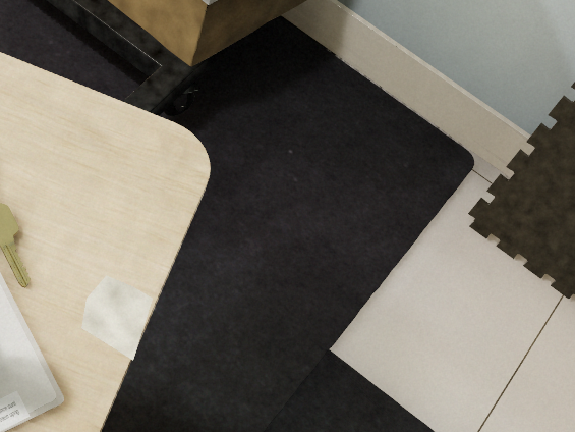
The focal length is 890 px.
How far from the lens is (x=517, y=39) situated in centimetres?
150.7

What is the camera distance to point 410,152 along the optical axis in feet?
5.376

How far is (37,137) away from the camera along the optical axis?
518mm

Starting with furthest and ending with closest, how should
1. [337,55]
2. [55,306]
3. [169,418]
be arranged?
1. [337,55]
2. [169,418]
3. [55,306]

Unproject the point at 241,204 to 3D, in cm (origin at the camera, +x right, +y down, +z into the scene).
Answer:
(-7.6, -1.9, 147.2)

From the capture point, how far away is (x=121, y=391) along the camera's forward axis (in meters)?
1.235

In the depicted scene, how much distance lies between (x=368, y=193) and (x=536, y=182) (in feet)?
0.897

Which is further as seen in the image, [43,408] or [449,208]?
[449,208]

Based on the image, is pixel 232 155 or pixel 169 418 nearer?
pixel 169 418

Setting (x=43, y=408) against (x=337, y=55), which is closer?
(x=43, y=408)

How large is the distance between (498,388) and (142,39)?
794 mm

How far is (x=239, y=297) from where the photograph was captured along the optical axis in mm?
1374

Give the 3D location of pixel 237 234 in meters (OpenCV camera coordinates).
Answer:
(-0.081, 0.031, 1.436)

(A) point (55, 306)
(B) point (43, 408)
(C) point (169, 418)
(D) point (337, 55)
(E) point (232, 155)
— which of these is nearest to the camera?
(B) point (43, 408)

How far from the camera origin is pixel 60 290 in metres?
0.468

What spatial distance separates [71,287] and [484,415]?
41.09 inches

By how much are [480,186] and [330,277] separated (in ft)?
1.244

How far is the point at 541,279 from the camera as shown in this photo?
1567 mm

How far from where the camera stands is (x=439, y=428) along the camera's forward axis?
1.353m

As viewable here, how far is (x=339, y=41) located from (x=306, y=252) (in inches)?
18.42

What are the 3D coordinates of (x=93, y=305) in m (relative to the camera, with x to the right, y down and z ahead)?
(-0.104, 0.048, 0.469)

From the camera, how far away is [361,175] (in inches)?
62.07

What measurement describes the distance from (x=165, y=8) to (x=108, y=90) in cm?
21.7
